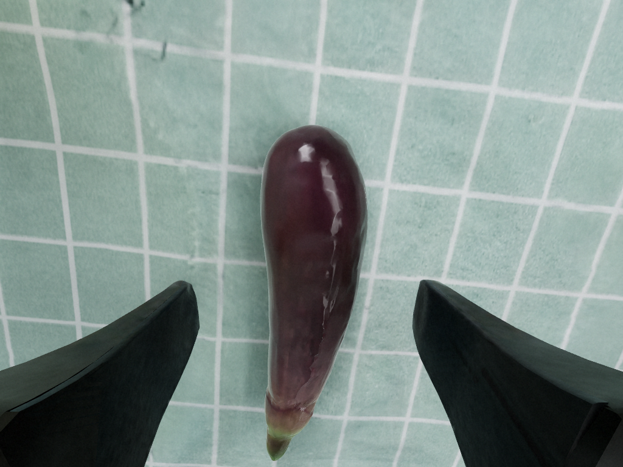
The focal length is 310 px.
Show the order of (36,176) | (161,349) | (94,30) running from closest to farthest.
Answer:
(161,349)
(94,30)
(36,176)

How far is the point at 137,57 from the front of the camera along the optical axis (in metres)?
0.13

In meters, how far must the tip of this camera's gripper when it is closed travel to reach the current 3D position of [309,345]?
0.03

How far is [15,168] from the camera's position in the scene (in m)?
0.15

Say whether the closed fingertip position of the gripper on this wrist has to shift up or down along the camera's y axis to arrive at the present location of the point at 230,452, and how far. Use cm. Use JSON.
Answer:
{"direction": "down", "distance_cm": 11.1}

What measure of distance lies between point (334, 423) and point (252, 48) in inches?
8.16

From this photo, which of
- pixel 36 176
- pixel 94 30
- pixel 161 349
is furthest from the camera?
pixel 36 176

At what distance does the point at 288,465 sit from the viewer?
20.1cm

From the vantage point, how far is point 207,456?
0.20 metres

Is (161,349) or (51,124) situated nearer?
(161,349)

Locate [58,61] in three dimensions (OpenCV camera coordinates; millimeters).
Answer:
(-108, -73, 134)

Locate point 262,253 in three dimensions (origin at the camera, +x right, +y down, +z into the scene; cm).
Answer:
(-2.5, 1.1, 16.2)

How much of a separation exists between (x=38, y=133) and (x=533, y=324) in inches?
10.68

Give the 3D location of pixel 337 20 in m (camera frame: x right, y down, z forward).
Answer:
(0.011, -0.091, 0.134)

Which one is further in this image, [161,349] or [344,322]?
[344,322]

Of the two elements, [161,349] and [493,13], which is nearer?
[161,349]

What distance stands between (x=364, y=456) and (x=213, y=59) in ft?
0.80

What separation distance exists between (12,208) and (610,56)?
288 millimetres

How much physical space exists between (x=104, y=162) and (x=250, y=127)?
0.07m

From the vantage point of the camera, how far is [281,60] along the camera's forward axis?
0.14 m

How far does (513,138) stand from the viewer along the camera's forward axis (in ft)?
0.48

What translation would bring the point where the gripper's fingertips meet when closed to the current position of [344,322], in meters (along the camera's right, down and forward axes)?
(0.015, 0.012, 0.018)

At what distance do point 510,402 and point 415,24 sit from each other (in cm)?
14.2

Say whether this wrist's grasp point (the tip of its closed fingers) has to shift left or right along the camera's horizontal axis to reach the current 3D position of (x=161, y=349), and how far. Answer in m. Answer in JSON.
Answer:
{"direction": "left", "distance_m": 0.043}

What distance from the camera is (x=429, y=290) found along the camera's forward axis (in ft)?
0.34

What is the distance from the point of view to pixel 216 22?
0.13 m

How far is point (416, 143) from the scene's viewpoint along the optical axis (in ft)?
0.49
